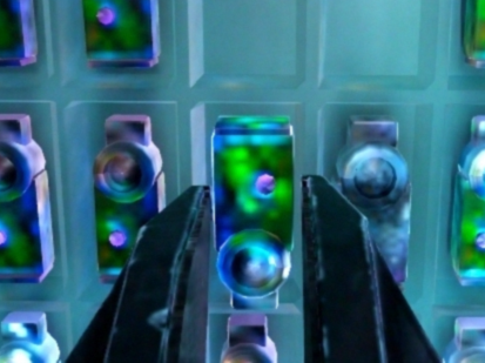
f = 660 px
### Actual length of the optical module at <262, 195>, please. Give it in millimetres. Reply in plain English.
It measures roughly 33mm.

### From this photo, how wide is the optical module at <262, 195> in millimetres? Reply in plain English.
Best guess: 13mm.

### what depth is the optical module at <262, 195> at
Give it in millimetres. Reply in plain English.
105mm.

